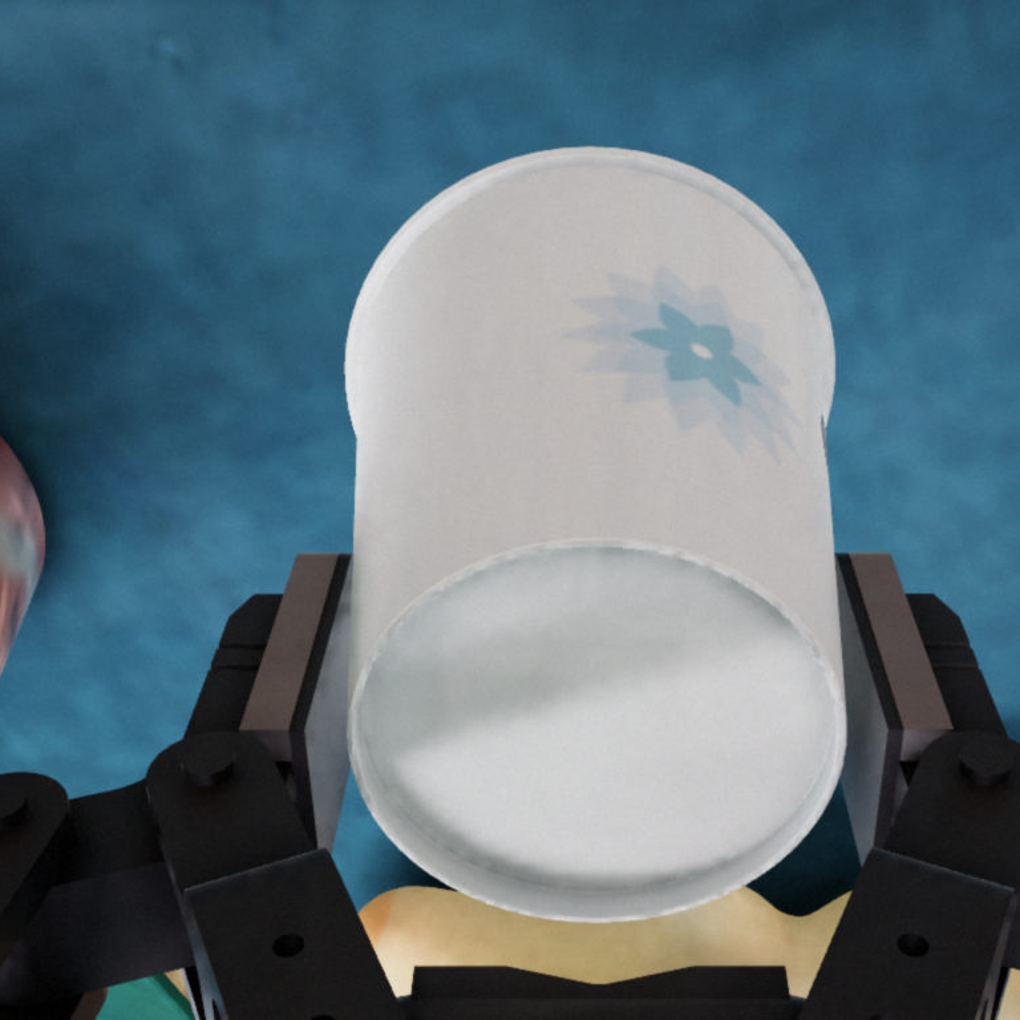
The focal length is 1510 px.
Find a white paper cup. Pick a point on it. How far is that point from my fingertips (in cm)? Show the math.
Where the fingertips would meet: at (593, 624), depth ≈ 18.7 cm
White paper cup: at (611, 570), depth ≈ 15.3 cm
Forward = object depth - fingertip depth = 15.3 - 18.7 = -3.4 cm
Right of the fingertips ≈ 0.2 cm
Down from the fingertips ≈ -0.8 cm
Total distance = √(forward² + right² + down²) = √((-3.4)² + 0.2² + (-0.8)²) = 3.5 cm
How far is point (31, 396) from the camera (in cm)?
36.4
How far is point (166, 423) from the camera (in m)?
0.367
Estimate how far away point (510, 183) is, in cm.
21.2
